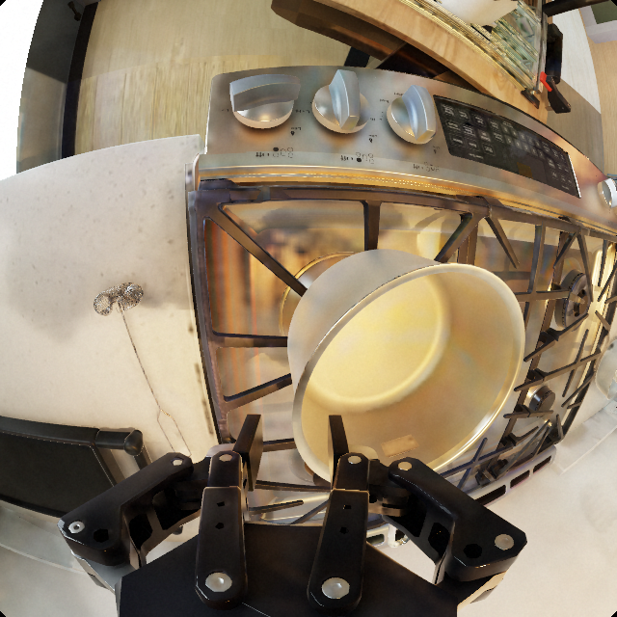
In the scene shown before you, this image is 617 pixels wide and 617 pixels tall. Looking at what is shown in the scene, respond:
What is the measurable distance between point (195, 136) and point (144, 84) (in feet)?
3.566

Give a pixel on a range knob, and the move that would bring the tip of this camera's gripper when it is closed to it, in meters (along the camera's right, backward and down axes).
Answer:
[261,110], offset (-0.029, -0.047, -0.217)

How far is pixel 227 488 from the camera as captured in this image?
0.078 metres

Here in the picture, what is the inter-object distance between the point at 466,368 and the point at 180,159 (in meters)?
0.315

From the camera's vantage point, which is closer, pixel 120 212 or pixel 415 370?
pixel 120 212

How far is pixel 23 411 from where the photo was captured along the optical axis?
26.0cm

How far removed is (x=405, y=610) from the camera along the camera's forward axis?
0.039 metres

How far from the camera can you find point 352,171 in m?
0.228

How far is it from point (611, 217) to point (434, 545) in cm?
64.3

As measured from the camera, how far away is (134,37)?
0.705 metres

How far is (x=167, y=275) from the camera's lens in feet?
0.835

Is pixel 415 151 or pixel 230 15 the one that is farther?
pixel 230 15

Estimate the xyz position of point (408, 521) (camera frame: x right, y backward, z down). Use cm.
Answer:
(3.8, -8.8, 8.0)

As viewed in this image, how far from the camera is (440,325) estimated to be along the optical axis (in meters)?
0.273

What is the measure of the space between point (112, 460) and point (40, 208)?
1.039ft

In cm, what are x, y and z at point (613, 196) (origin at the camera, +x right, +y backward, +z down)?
(53.8, -29.7, -19.8)

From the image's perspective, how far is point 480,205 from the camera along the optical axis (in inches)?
9.75

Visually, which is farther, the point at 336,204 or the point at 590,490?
the point at 590,490
